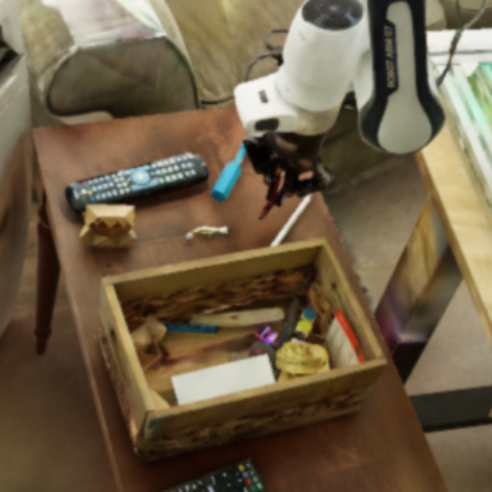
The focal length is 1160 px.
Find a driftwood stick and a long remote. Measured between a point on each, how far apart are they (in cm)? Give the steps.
Driftwood stick: pixel (273, 313), depth ~ 151.5 cm
Long remote: pixel (120, 186), depth ~ 160.0 cm
Difference in the image plane ~ 26.5 cm
Depth difference = 160.0 - 151.5 = 8.5 cm
Total distance = sqrt(difference in the image plane**2 + depth difference**2) = sqrt(26.5**2 + 8.5**2) = 27.8 cm
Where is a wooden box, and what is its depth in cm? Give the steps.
Position in the image: (172, 299)
Edge pixels: (109, 373), (364, 314)
Apparent size = sqrt((364 - 109)**2 + (373 - 314)**2) = 262 px
Actual size ~ 31.9 cm
Depth = focal length * actual size / apparent size = 1160 * 31.9 / 262 = 141.2 cm
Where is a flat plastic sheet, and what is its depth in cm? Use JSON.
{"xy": [123, 24], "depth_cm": 166.9}
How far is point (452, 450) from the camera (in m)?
2.11
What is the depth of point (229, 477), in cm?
137.1
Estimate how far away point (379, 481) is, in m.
1.42
